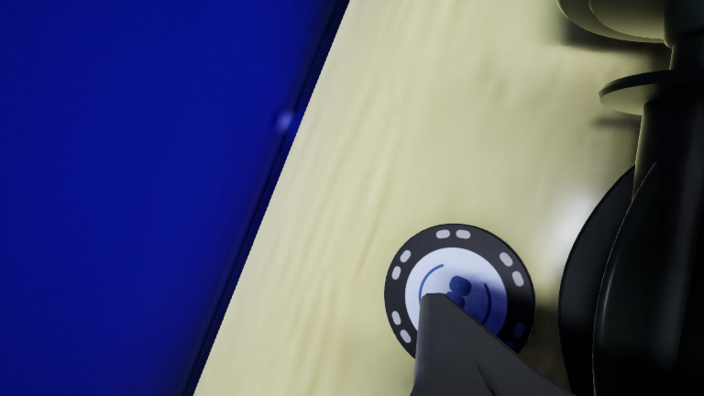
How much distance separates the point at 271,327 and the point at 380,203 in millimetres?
56

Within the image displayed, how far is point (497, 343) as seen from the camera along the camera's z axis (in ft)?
0.210

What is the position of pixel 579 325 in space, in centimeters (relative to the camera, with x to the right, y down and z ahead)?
(4.4, 2.5, 9.0)

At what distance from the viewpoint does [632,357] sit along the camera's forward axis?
0.258ft

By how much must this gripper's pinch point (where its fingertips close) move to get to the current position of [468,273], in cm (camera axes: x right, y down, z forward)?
(1.5, -0.4, 2.8)

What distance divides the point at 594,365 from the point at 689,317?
1.7 centimetres

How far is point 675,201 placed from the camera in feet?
0.252

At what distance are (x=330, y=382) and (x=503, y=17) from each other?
0.380ft

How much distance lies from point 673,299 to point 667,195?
0.017 m

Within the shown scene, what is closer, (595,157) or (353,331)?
(595,157)

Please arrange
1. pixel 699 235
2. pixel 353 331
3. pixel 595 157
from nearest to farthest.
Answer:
pixel 699 235 → pixel 595 157 → pixel 353 331

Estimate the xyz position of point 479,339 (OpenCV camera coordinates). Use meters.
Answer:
(0.018, 0.020, 0.065)

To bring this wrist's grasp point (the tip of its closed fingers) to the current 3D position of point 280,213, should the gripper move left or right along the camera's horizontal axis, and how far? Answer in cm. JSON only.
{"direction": "left", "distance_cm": 4.0}

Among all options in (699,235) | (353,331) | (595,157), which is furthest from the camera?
(353,331)

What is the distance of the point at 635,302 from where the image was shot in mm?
78

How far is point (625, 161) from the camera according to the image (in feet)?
0.355

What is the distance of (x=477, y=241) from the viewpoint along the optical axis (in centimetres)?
11.9

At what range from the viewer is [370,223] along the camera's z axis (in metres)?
0.138

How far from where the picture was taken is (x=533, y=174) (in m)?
0.118

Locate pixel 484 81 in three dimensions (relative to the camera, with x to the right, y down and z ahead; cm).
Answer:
(3.6, -3.2, 12.5)

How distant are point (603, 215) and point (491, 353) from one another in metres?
0.044

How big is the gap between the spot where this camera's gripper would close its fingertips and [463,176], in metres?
0.048

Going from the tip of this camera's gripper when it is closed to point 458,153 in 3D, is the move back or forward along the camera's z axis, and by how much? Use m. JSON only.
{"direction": "forward", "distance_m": 0.035}

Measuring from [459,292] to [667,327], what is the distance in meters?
0.050

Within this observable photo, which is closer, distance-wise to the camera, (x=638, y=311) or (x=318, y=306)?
(x=638, y=311)

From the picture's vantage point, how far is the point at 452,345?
63mm
